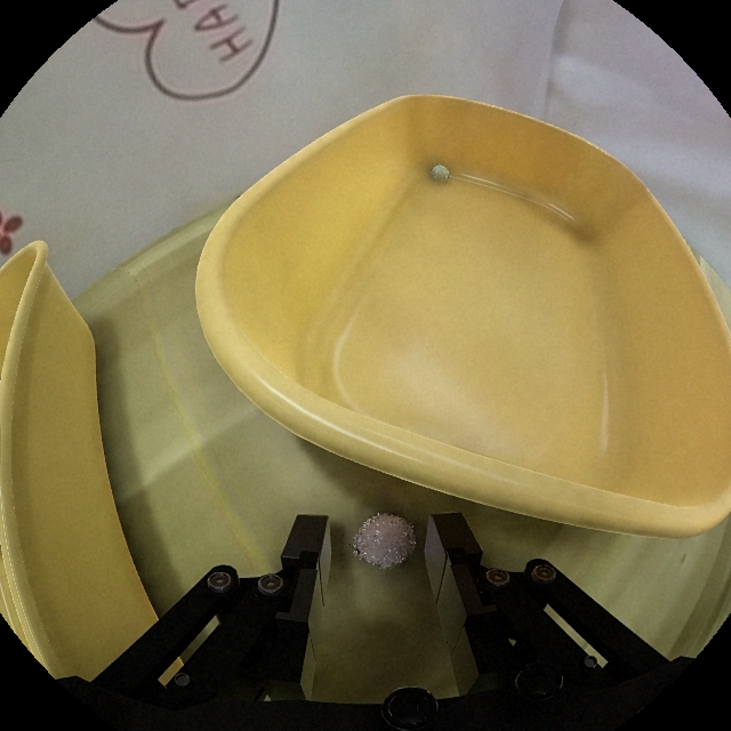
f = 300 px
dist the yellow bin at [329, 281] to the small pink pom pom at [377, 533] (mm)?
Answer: They're about 96 mm apart.
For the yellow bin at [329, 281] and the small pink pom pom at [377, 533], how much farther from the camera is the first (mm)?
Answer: About 47 mm.
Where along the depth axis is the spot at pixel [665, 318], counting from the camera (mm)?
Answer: 85 mm.
